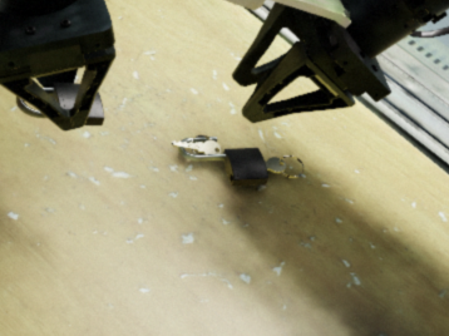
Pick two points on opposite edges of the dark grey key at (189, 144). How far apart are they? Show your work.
Real span ~ 3.9 cm
Endpoints: (171, 144), (219, 144)
Span in pixels = 219 - 171 = 48 px
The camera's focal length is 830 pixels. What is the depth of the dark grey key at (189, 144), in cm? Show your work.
Distance = focal length * real span / span in pixels = 830 * 3.9 / 48 = 67.4 cm
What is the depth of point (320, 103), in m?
0.612
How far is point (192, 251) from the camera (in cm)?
58.5
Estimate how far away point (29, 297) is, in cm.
52.4
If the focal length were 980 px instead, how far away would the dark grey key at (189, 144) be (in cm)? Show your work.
Distance = focal length * real span / span in pixels = 980 * 3.9 / 48 = 79.6 cm
